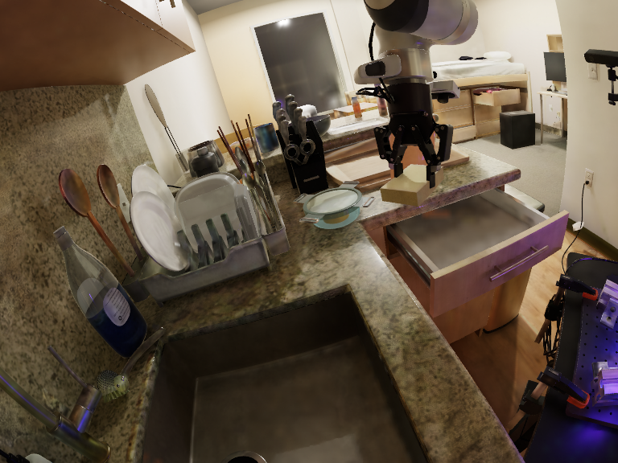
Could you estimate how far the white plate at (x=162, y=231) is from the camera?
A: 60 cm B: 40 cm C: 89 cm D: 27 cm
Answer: A: 60 cm
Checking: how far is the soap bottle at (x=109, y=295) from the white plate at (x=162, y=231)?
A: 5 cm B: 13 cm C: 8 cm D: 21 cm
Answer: D: 21 cm
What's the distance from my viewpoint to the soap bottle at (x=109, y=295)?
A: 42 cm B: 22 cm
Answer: A: 42 cm
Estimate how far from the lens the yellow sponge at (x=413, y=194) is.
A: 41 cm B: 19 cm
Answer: A: 41 cm
